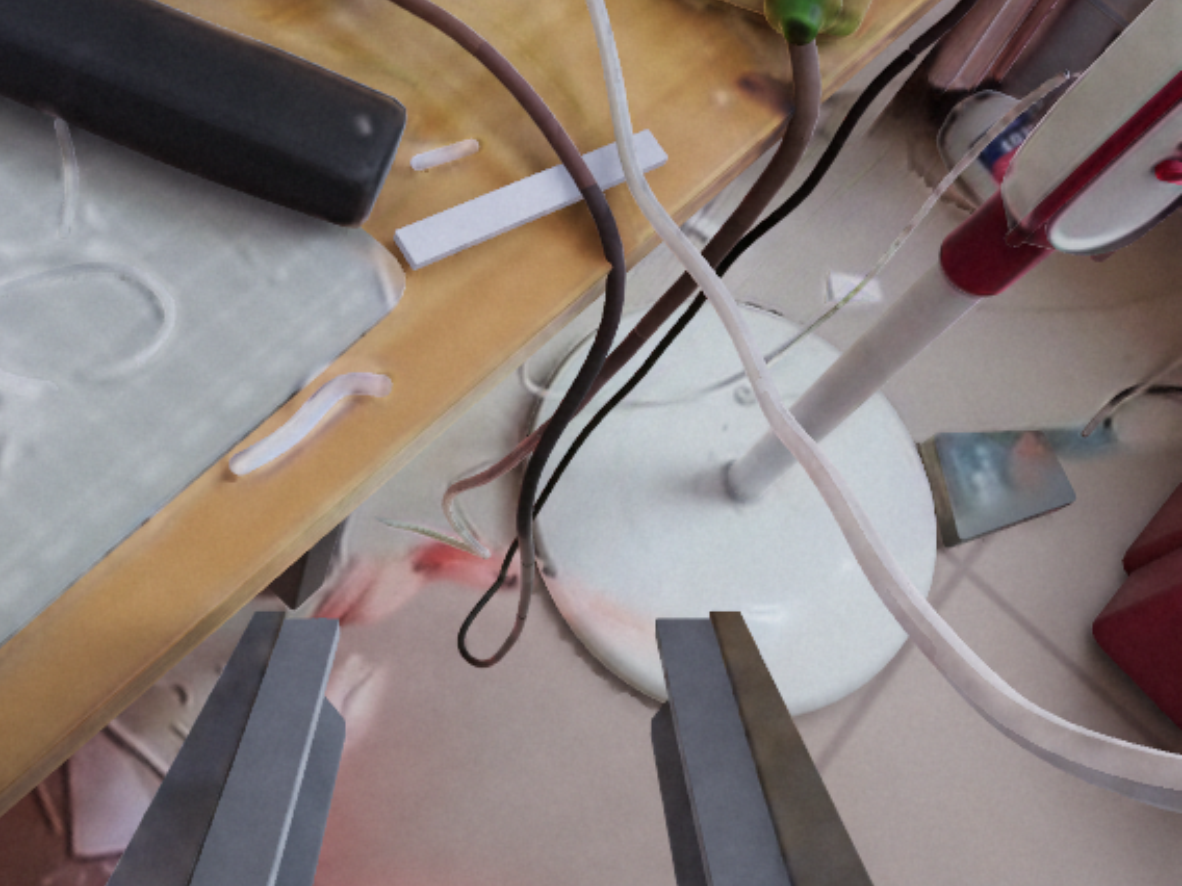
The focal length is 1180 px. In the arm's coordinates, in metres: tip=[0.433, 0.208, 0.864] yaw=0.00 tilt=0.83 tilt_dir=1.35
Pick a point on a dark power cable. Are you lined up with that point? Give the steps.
Dark power cable: at (556, 142)
Where the gripper would land if it went straight down: below the picture
Error right in the picture ≈ 0.019 m
Error up in the picture ≈ 0.119 m
Picture right, in the arm's axes = (cos(yaw), sin(yaw)) = (cos(0.00), sin(0.00)) = (1.000, 0.000)
Picture up, in the arm's axes = (-sin(yaw), cos(yaw)) = (0.000, 1.000)
Move = error right * picture right + error up * picture up = 0.019 * (1.000, 0.000) + 0.119 * (0.000, 1.000) = (0.019, 0.119) m
Goal = tip + move = (0.433, 0.208) + (0.019, 0.119) = (0.452, 0.327) m
Length of the move = sqrt(0.019^2 + 0.119^2) = 0.121 m
Lined up (within 0.02 m)? 0.121 >= 0.02, so no
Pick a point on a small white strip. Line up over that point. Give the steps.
Small white strip: at (537, 198)
Where the gripper would land if it went straight down: below the picture
Error right in the picture ≈ 0.015 m
Error up in the picture ≈ 0.107 m
Picture right, in the arm's axes = (cos(yaw), sin(yaw)) = (cos(0.00), sin(0.00)) = (1.000, 0.000)
Picture up, in the arm's axes = (-sin(yaw), cos(yaw)) = (0.000, 1.000)
Move = error right * picture right + error up * picture up = 0.015 * (1.000, 0.000) + 0.107 * (0.000, 1.000) = (0.015, 0.107) m
Goal = tip + move = (0.433, 0.208) + (0.015, 0.107) = (0.448, 0.315) m
Length of the move = sqrt(0.015^2 + 0.107^2) = 0.108 m
Already lined up (within 0.02 m)? 0.108 >= 0.02, so no
